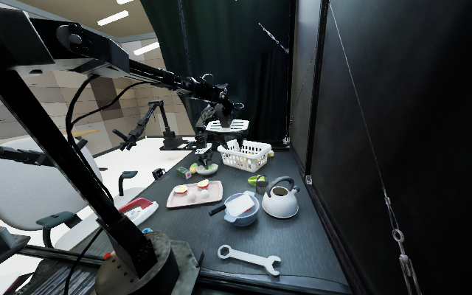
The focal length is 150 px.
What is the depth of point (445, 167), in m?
0.174
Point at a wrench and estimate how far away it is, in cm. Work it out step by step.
Location: (268, 262)
Edges: (218, 248), (272, 266)
Size in pixels = sqrt((272 - 218)^2 + (266 - 248)^2) = 57 px
Physical size ≈ 14.3 cm
Depth = focal length * physical size / size in pixels = 150 * 14.3 / 57 = 37.6 cm
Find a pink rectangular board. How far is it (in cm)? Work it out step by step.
Location: (176, 198)
Edges: (168, 197), (222, 190)
Size in pixels = sqrt((222 - 168)^2 + (197 - 190)^2) = 54 px
Physical size ≈ 22.4 cm
Depth = focal length * physical size / size in pixels = 150 * 22.4 / 54 = 62.2 cm
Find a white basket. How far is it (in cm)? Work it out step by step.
Location: (267, 150)
Edges: (220, 152), (266, 159)
Size in pixels = sqrt((266 - 220)^2 + (159 - 152)^2) = 47 px
Physical size ≈ 26.7 cm
Depth = focal length * physical size / size in pixels = 150 * 26.7 / 47 = 85.2 cm
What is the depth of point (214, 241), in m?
0.446
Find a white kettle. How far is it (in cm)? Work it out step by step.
Location: (276, 198)
Edges: (278, 219), (282, 176)
Size in pixels = sqrt((282 - 278)^2 + (219 - 176)^2) = 43 px
Physical size ≈ 14.1 cm
Depth = focal length * physical size / size in pixels = 150 * 14.1 / 43 = 49.2 cm
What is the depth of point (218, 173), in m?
0.829
